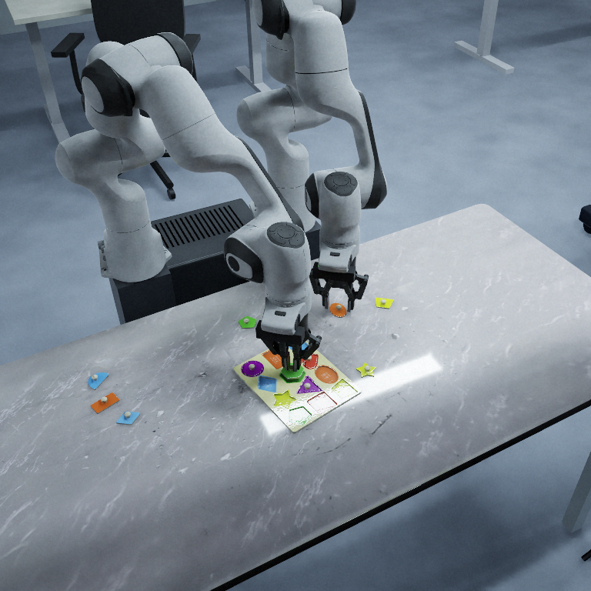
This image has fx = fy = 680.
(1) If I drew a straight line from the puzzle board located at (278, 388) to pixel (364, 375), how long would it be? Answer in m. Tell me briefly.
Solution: Close to 0.19 m.
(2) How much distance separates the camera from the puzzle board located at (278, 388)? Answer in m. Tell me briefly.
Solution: 1.42 m, roughly.
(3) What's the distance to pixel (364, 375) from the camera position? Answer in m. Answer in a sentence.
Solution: It's 1.45 m away.
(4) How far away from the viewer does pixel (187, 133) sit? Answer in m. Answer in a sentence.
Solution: It's about 1.19 m away.
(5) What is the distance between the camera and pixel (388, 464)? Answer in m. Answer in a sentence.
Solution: It's roughly 1.28 m from the lens.
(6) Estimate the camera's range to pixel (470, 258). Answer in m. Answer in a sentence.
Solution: It's about 1.77 m away.
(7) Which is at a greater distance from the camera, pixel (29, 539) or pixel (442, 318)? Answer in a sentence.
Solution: Pixel (442, 318) is more distant.
